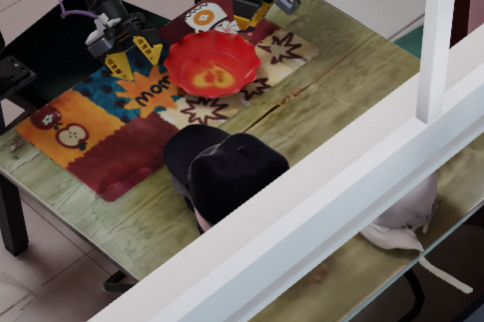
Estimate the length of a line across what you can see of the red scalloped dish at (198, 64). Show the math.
Real span ≈ 18.7 cm
Opposite edges: (167, 56), (256, 71)
Apparent span = sqrt((256 - 167)^2 + (71 - 56)^2) = 90 px
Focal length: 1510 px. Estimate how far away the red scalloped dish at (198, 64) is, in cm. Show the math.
Distance = focal length * real span / apparent span = 1510 * 18.7 / 90 = 313.7 cm
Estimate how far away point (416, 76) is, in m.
2.45
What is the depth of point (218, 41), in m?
3.17
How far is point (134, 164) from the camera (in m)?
2.96
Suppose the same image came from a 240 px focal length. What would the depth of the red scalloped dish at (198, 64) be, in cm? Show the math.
Distance = focal length * real span / apparent span = 240 * 18.7 / 90 = 49.9 cm
